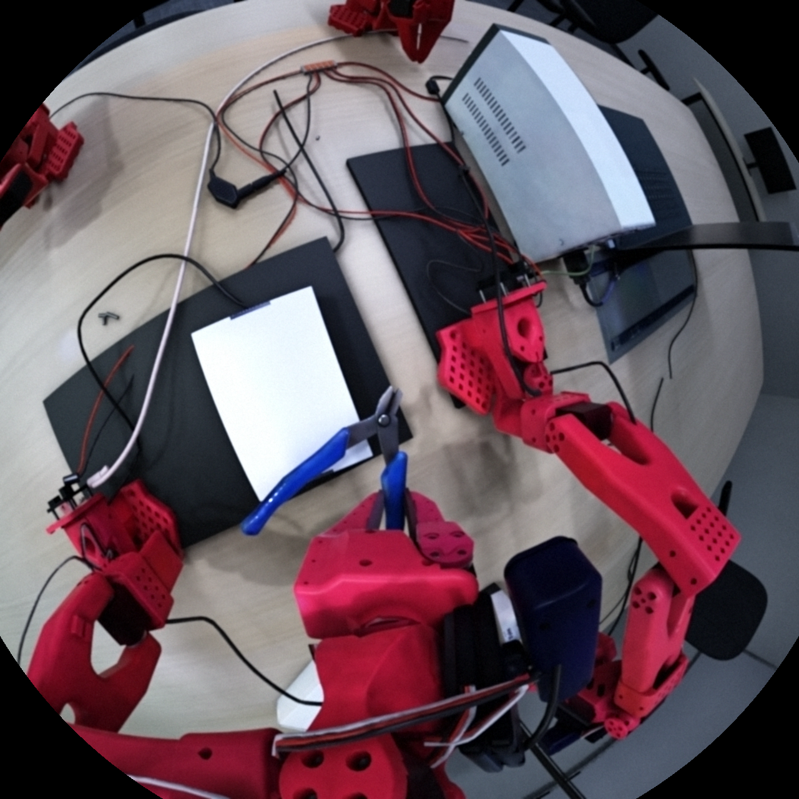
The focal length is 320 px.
fingertip-to-power supply at (520, 90) distance	33.7 cm
